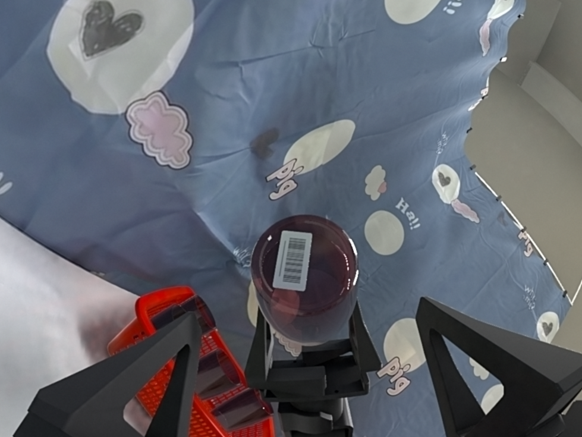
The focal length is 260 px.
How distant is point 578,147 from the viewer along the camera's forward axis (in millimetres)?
833

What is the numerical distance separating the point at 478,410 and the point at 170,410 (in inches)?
4.71

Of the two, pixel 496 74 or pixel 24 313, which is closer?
pixel 24 313

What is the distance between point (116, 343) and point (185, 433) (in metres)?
0.302

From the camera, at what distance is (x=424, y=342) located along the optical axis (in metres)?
0.094

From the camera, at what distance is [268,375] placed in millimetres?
206

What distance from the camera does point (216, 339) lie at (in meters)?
0.499

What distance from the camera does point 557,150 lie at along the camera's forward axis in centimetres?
98.7

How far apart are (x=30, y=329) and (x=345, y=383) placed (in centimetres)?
34.1

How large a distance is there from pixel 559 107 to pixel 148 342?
6.031 feet

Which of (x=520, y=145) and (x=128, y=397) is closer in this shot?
(x=128, y=397)

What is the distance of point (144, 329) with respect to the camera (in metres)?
0.264

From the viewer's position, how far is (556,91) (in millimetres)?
793

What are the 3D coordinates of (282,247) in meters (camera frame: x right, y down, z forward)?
(-0.004, 0.014, 0.131)

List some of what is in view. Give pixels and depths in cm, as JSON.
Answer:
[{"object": "purple drinking glass", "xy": [302, 255], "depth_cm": 12.8}]

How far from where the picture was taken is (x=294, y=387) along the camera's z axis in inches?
7.83

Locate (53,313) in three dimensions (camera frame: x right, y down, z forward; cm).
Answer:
(-29.8, 11.2, 21.9)

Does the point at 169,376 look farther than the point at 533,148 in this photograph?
No
